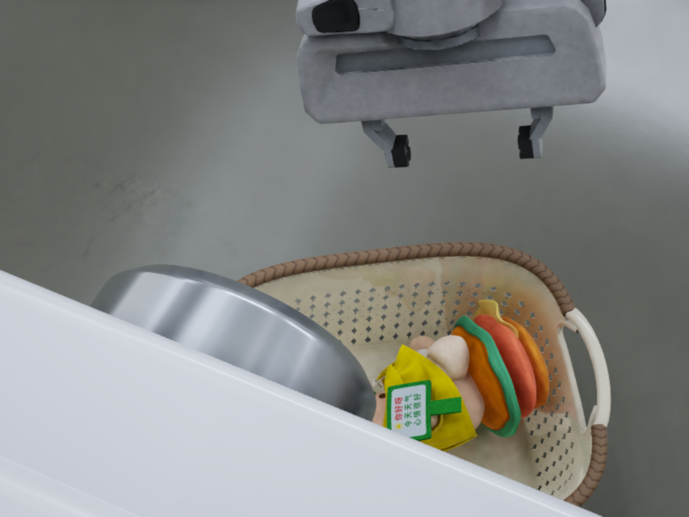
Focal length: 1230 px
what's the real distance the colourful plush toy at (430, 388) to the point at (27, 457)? about 766 millimeters
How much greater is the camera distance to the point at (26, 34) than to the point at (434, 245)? about 248 millimeters
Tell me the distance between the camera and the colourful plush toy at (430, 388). about 940 millimeters
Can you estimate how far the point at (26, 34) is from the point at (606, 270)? about 604 millimeters
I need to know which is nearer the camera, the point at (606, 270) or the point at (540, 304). the point at (540, 304)
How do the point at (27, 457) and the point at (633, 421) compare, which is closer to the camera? the point at (27, 457)
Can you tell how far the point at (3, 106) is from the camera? about 1176 millimeters
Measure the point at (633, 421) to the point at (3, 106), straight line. about 651 millimeters
